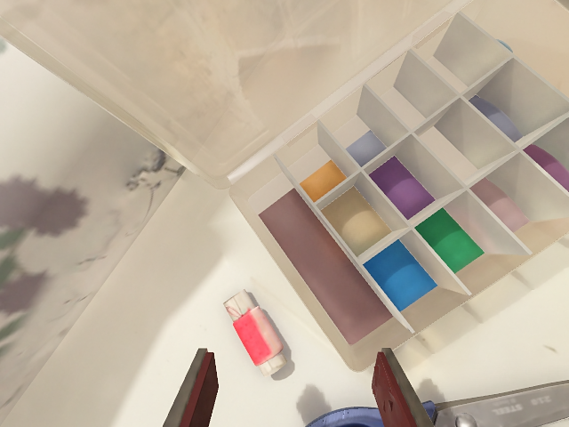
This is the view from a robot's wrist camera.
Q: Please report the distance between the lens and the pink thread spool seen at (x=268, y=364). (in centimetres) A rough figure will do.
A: 14
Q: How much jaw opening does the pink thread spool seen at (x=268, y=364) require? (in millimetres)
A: 21
